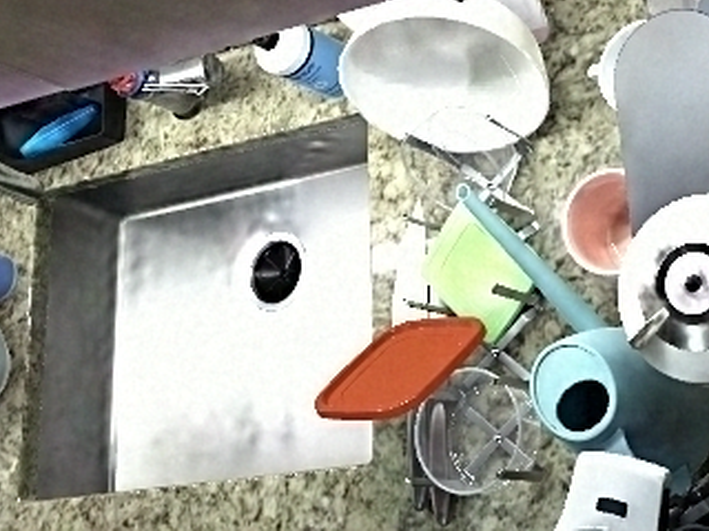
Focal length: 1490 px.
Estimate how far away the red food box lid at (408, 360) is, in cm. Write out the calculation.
True size ≈ 16.5 cm
Endpoints: (340, 420), (461, 316)
Size in pixels = sqrt((461 - 340)^2 + (420 - 316)^2) = 160 px
Depth = focal length * true size / size in pixels = 1490 * 16.5 / 160 = 153.7 cm
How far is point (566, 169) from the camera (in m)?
1.54
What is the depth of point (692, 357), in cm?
108.7
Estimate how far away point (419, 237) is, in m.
1.60
